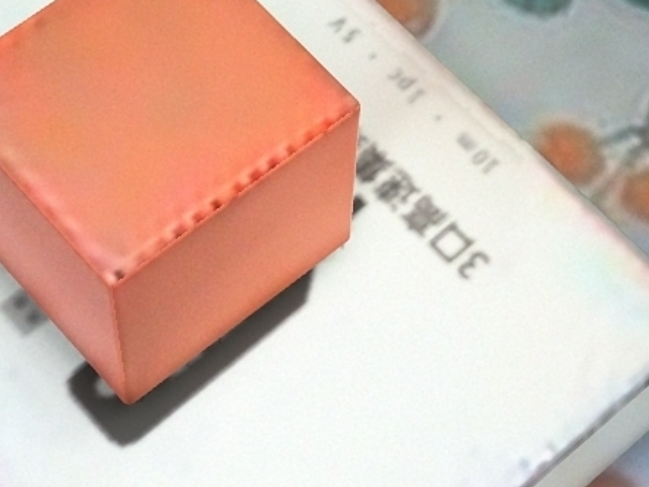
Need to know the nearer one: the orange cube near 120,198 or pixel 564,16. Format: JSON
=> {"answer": "orange cube near 120,198"}
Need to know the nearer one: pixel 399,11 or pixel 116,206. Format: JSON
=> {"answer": "pixel 116,206"}
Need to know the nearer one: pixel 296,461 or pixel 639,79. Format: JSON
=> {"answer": "pixel 296,461"}
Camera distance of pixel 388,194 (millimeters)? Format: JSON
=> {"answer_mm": 545}
